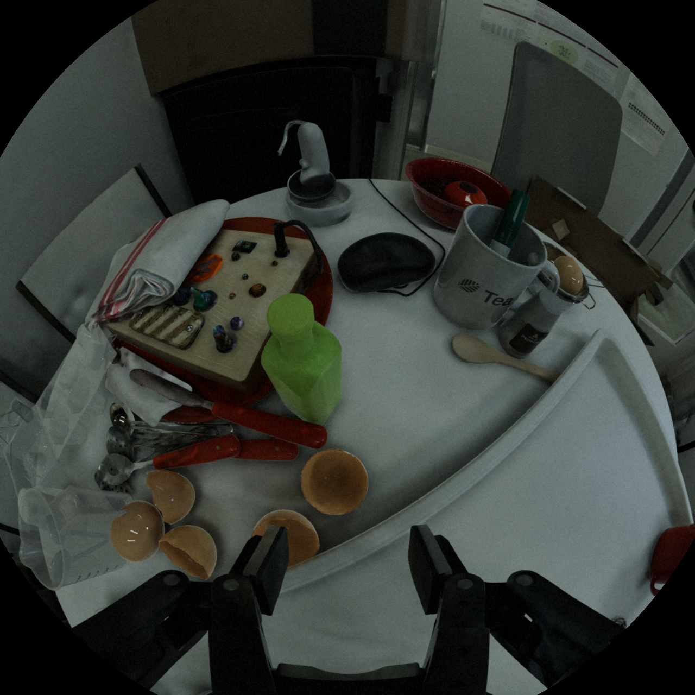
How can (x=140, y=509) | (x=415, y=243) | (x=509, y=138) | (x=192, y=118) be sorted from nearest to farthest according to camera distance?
(x=140, y=509) → (x=415, y=243) → (x=509, y=138) → (x=192, y=118)

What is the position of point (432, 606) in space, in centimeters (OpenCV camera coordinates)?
(2.9, 8.7, 5.9)

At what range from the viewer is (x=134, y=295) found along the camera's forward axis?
0.174 metres

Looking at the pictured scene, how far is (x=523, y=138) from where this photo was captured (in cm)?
41.9

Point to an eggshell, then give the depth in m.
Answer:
[330,481], 0.189 m

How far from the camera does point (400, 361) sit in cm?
23.9

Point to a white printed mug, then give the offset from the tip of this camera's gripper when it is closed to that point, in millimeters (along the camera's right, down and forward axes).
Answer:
(465, 278), offset (99, -143, 110)

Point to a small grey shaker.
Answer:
(542,305)

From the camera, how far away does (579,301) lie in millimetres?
248

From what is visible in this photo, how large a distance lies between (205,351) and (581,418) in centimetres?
35.7

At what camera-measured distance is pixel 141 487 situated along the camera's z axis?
175 mm

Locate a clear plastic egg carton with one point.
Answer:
[63,427]

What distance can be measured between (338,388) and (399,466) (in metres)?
0.079

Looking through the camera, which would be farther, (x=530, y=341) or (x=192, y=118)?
(x=192, y=118)

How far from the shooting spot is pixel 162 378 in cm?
19.8

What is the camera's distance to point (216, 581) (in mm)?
54

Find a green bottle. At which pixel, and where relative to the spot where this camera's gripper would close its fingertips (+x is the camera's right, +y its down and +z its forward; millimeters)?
(304, 389), offset (-22, -63, 37)

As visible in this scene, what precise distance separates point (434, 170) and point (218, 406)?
1.420ft

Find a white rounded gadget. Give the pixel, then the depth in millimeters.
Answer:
[313, 168], 293 millimeters

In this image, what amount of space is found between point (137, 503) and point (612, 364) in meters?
0.506

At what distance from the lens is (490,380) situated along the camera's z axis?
0.758 feet

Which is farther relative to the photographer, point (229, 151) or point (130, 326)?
point (229, 151)

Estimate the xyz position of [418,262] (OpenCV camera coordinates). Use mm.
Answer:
(72, -87, 263)
